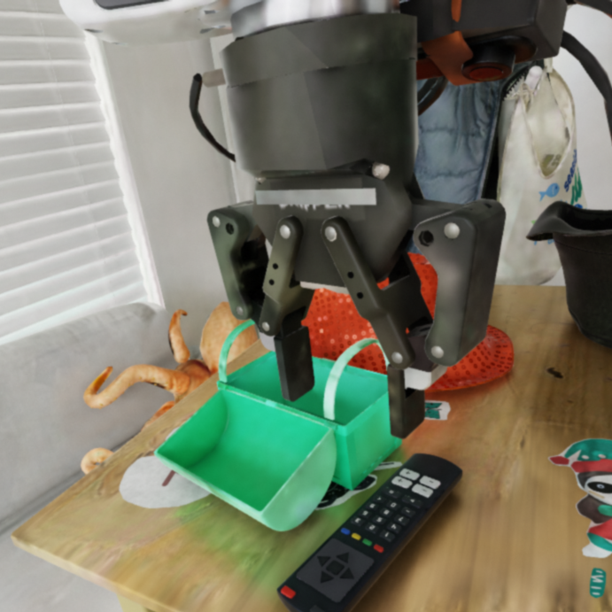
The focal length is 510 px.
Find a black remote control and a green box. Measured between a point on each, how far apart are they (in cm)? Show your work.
Black remote control: pixel (395, 524), depth ≈ 30.9 cm
Green box: pixel (282, 460), depth ≈ 38.8 cm
Offset in the image plane ≈ 7.0 cm
Depth offset = 38.8 − 30.9 = 7.9 cm
Total distance = √(offset in the image plane² + depth offset²) = √(7.0² + 7.9²) = 10.6 cm
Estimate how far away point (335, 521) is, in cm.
34.6
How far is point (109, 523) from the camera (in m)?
0.376
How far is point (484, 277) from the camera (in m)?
0.187
